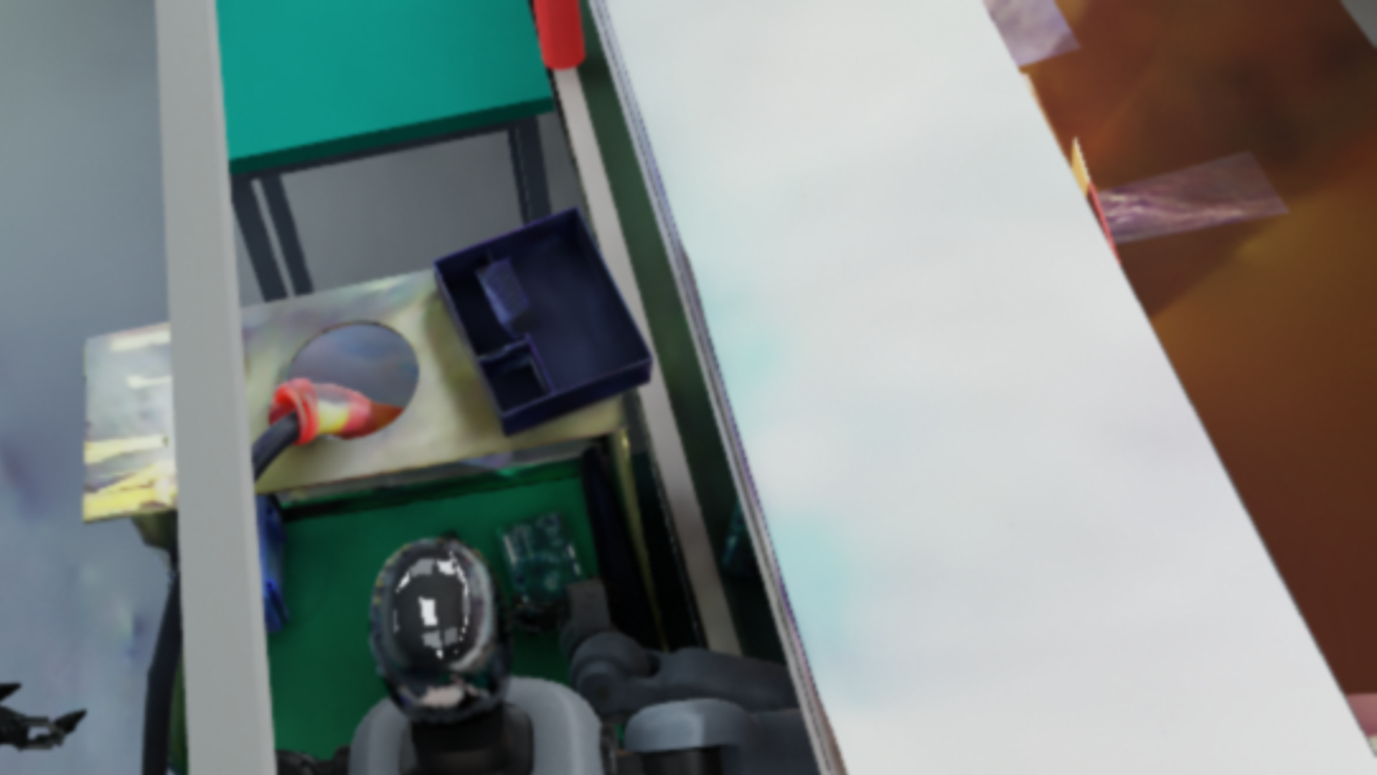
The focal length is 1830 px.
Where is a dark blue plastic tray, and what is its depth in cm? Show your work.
Pixel: (532, 313)
Edges: (467, 356), (616, 286)
Size in pixels = sqrt((616 - 467)**2 + (356 - 286)**2) = 165 px
Real size ~ 20.2 cm
Depth = focal length * real size / size in pixels = 1830 * 20.2 / 165 = 224.0 cm
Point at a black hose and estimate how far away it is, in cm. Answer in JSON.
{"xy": [161, 684], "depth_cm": 220.4}
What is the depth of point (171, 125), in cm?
120.9
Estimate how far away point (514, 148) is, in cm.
390.7
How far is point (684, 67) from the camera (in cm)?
241.9
